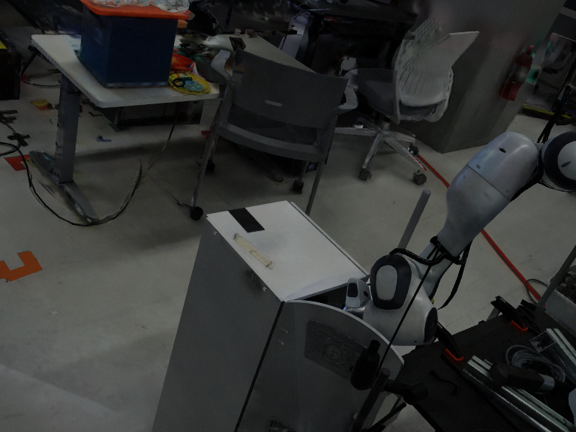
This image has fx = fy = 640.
Which sits further from the lens, the black handheld cylinder at [504, 377] or the yellow plate at [206, 86]?
a. the black handheld cylinder
b. the yellow plate
-> b. the yellow plate
How far back from the lens is the gray coiled cable at [560, 375]?
a. 0.89 meters
b. 1.47 meters
-> b. 1.47 meters
Which has the larger depth value, the surface at [537, 151] or the surface at [227, 138]?
a. the surface at [537, 151]
b. the surface at [227, 138]
-> b. the surface at [227, 138]
